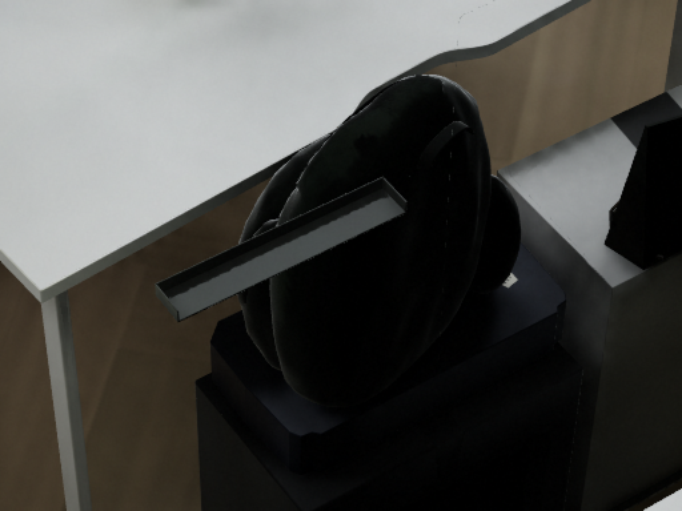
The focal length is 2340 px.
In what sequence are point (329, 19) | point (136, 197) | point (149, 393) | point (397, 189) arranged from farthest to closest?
point (149, 393) > point (329, 19) > point (136, 197) > point (397, 189)

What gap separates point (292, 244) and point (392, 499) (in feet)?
1.883

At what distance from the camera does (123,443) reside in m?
3.596

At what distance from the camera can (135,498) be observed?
352.5 centimetres

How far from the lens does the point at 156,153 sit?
2.999 m

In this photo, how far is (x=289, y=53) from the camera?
10.279 feet

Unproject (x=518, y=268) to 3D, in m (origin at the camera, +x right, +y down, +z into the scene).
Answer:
(0.243, 0.017, 3.200)

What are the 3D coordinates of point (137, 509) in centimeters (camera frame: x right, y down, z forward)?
(-30.4, 38.0, 351.2)

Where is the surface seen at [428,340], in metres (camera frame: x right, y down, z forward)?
(0.114, 0.110, 3.054)

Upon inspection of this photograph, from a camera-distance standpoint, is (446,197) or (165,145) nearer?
(446,197)

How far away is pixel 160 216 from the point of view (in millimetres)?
2922

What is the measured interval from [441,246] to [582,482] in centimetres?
66.7

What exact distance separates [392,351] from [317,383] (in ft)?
0.343

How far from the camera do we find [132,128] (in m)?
3.031

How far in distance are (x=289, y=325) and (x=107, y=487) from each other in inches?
30.69

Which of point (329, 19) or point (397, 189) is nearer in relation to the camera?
point (397, 189)

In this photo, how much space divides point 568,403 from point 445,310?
28.8 centimetres

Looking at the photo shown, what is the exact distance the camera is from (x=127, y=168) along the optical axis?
2980 millimetres

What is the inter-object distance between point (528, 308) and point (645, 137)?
0.320 metres

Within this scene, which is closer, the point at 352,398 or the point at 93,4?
the point at 352,398

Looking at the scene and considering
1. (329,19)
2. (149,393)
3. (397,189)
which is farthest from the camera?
(149,393)

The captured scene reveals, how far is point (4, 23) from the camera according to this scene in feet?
10.401

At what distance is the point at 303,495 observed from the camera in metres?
3.032
